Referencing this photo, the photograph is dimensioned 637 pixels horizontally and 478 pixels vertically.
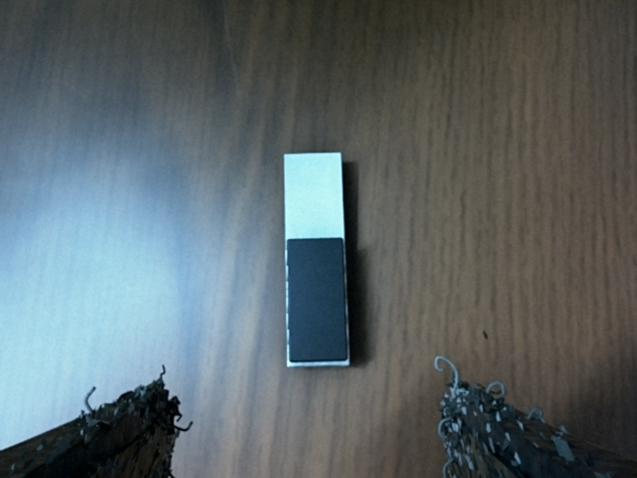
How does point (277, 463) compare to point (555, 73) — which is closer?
point (277, 463)

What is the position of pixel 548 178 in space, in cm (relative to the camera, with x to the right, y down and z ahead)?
(7.1, -1.9, 18.0)

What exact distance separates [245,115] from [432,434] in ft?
0.36

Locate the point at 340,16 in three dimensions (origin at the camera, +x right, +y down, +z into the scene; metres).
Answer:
(0.007, -0.074, 0.193)

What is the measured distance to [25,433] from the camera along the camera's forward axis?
6.43 inches

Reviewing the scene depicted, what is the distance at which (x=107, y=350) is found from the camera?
168mm

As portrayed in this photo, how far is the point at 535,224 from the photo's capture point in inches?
6.95

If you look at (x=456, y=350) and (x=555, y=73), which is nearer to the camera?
(x=456, y=350)

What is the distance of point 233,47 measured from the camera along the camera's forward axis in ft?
0.63

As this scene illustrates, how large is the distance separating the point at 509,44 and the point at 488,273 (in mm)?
77

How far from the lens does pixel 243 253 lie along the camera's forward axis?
17.5 centimetres

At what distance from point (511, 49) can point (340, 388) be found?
121 mm

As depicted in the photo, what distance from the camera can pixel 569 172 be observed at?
180 millimetres

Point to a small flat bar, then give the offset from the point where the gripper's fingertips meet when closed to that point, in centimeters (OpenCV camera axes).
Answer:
(311, 251), offset (0.0, -2.6, 6.9)

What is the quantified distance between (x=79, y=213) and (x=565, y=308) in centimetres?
14.8

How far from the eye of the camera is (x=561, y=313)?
170 mm

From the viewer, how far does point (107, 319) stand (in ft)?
0.56
